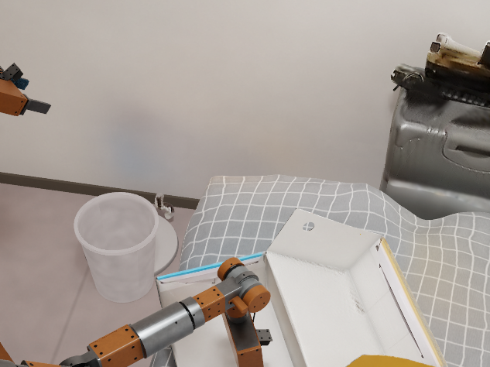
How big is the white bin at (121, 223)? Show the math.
True span ≈ 31.4 cm
Edge pixels: (116, 192), (116, 301)
Span in pixels = 301 - 192 = 109 px
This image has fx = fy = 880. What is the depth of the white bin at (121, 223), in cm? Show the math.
Depth = focal length × true span / span in pixels = 880 × 31.4 / 109 = 253.5 cm
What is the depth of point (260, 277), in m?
1.86
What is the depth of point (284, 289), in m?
1.75
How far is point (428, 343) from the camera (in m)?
1.72
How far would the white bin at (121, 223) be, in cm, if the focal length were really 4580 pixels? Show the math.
Depth = focal length × true span / span in pixels = 4580 × 31.4 / 109 = 1319.4 cm
